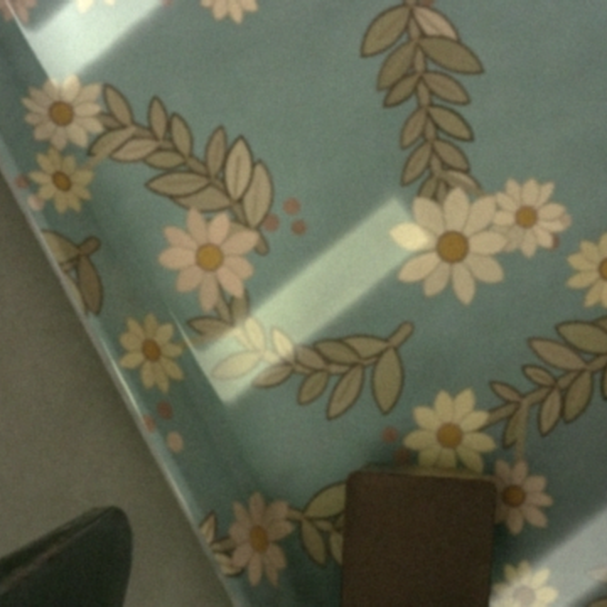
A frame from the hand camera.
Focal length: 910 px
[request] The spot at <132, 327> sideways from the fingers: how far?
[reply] left: 0.050 m
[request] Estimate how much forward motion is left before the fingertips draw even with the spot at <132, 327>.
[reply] approx. 0.040 m
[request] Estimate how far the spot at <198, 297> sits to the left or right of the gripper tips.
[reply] left: 0.039 m
